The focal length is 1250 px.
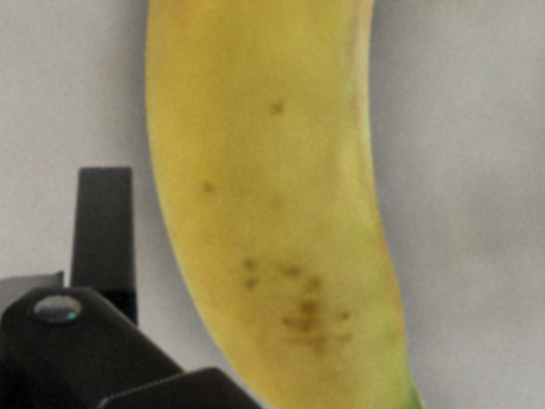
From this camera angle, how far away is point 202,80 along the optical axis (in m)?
0.206

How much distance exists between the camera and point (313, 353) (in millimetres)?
229

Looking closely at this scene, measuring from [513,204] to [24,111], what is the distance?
10.1cm

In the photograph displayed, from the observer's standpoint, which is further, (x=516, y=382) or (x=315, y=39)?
(x=516, y=382)

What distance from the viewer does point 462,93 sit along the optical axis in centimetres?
24.9

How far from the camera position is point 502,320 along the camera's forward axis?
0.272m

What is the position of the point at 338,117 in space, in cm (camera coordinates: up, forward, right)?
(1.5, 21.1, 1.1)

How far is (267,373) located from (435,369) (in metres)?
0.057

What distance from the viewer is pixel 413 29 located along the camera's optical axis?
0.243m

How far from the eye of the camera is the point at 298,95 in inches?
8.15

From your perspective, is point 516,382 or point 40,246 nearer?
point 40,246

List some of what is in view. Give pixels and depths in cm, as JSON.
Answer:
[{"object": "yellow banana", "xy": [255, 99], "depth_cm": 20.6}]

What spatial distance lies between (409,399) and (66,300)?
0.139 meters

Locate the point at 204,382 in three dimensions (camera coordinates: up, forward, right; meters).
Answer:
(-0.015, 0.102, -0.006)

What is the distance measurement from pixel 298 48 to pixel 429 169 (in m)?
0.061

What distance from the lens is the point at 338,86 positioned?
0.208 m

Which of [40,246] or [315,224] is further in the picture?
[40,246]

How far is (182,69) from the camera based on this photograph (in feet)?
0.684
